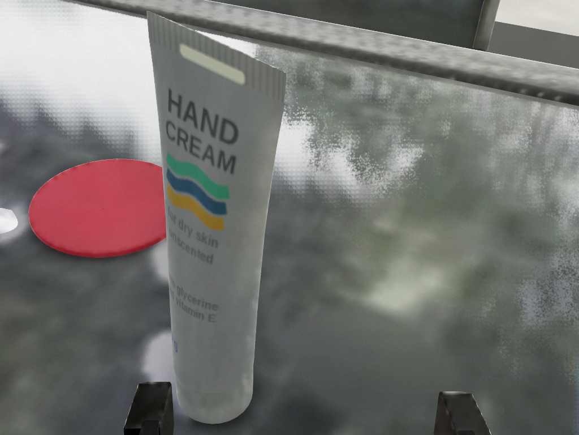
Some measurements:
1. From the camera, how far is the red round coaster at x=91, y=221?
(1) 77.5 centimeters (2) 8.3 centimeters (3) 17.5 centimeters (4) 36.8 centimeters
(4) 36.8 centimeters
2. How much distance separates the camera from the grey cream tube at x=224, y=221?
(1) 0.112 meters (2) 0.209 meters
(2) 0.209 meters
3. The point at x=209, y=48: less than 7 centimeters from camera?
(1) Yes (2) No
(2) No
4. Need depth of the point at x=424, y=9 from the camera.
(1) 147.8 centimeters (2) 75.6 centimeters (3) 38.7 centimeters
(2) 75.6 centimeters
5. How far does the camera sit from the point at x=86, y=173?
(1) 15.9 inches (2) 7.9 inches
(1) 15.9 inches
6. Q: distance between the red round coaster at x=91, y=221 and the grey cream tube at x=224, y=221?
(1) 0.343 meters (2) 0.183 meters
(2) 0.183 meters
